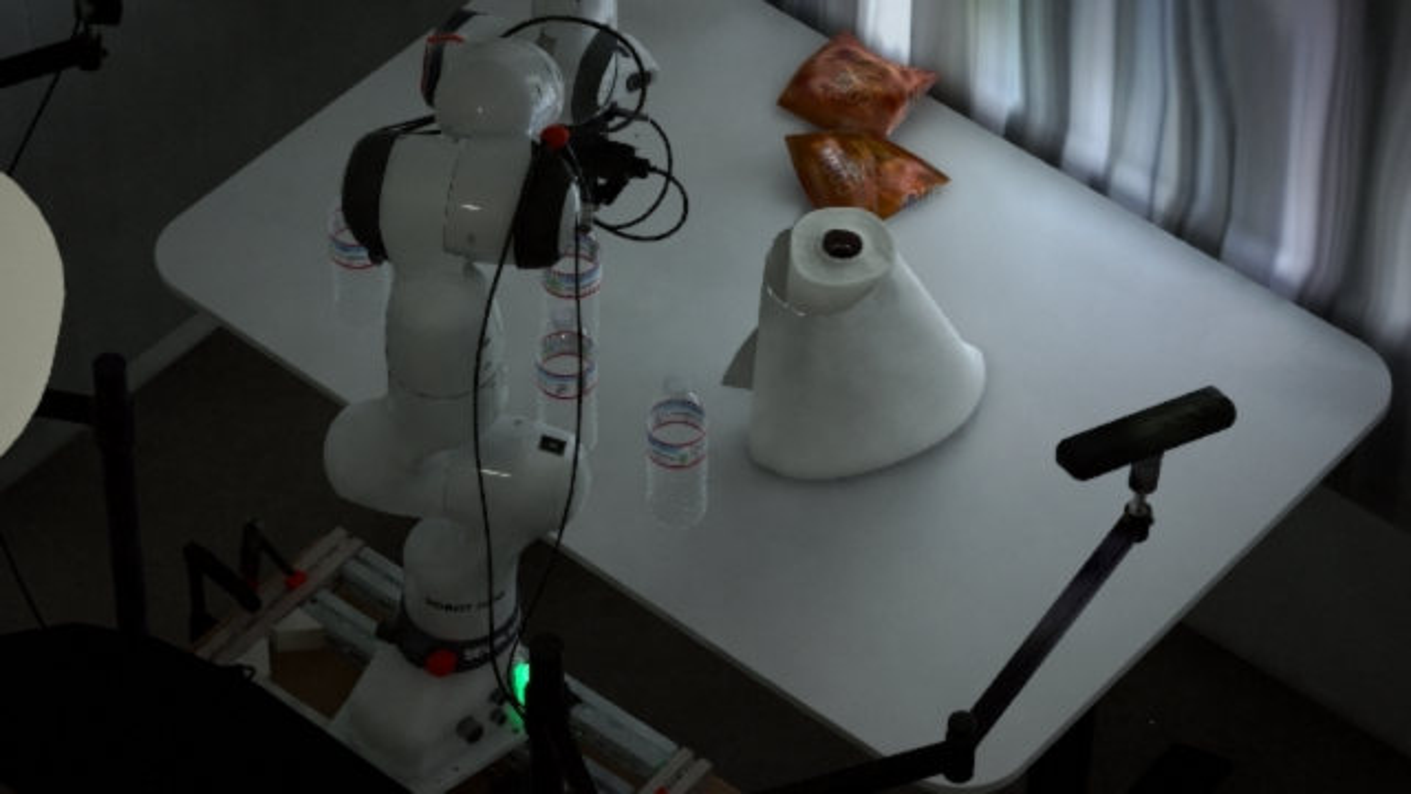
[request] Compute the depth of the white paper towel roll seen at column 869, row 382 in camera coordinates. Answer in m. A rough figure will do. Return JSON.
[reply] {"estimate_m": 4.4}
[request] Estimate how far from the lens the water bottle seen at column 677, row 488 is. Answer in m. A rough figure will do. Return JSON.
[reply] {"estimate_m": 4.4}
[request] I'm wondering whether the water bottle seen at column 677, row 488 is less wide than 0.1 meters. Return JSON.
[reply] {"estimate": true}
